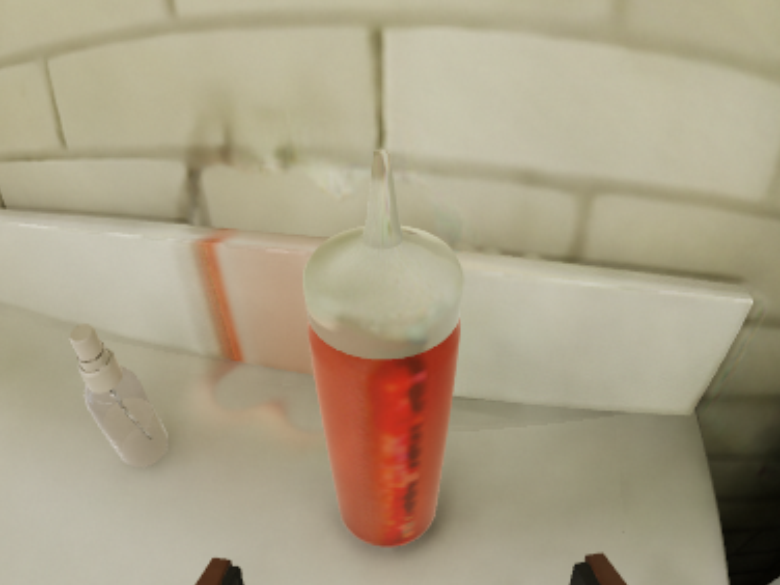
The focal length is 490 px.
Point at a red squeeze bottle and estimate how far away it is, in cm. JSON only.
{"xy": [364, 422], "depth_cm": 15.6}
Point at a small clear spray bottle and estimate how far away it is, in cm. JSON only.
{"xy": [140, 422], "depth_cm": 23.6}
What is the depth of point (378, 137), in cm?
23.6
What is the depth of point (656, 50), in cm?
18.2
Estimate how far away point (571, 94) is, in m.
0.204
